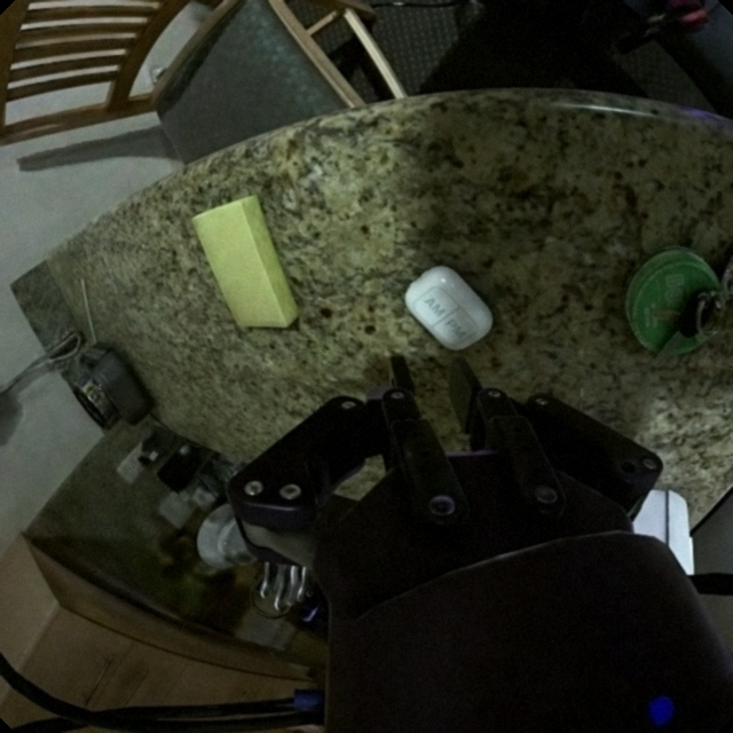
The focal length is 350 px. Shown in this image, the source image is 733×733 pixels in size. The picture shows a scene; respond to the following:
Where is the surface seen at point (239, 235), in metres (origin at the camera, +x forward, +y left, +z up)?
(0.251, 0.100, 0.104)

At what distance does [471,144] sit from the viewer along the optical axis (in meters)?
0.168

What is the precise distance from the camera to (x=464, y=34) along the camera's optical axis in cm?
67.7

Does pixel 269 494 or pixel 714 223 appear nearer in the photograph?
pixel 269 494

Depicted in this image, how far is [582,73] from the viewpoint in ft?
2.019

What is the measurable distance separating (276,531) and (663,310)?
23.1 centimetres

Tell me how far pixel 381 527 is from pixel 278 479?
29 mm

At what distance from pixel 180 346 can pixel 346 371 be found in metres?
0.272

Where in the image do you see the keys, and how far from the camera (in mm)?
[699, 309], 134 mm

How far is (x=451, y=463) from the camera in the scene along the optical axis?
9.4 centimetres

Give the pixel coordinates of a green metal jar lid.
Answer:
(669, 280)

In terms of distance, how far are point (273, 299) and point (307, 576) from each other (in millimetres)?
575

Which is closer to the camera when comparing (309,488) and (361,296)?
(309,488)

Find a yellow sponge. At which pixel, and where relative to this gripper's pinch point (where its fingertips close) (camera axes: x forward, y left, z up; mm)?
(254, 266), offset (94, 120, 86)

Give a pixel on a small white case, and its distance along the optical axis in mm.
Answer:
(470, 322), 222 mm

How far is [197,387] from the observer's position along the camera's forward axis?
506 millimetres

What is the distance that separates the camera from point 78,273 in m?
0.472

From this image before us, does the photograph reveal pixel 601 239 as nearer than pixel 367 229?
Yes

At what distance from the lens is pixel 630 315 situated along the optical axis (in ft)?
0.567

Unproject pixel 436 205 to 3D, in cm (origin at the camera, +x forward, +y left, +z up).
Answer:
(20.2, -4.4, 10.2)

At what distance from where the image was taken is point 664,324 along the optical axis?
0.163 meters

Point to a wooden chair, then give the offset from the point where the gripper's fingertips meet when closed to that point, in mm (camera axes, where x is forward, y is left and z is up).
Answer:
(277,60), offset (255, 182, 533)

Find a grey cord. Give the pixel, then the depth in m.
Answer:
(7, 387), 0.464 m
